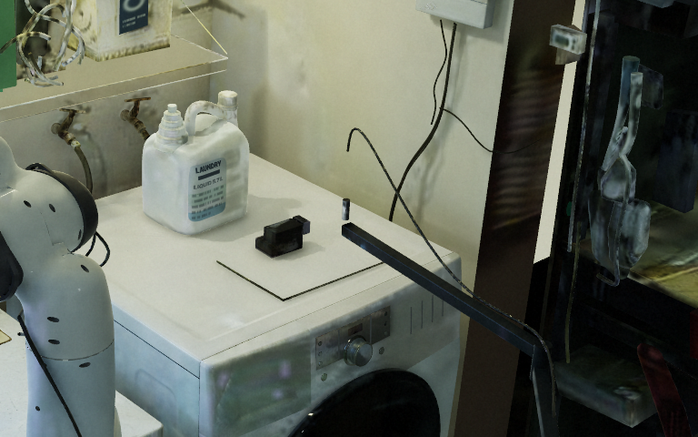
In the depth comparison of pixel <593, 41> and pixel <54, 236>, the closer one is pixel <54, 236>.
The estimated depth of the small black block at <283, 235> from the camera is 8.4 feet.
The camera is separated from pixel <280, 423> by 7.7 feet.
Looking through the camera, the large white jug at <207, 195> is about 8.6 feet away.
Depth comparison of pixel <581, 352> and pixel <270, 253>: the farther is pixel <581, 352>.
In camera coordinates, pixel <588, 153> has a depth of 9.3 feet.
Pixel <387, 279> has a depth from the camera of 8.3 feet.
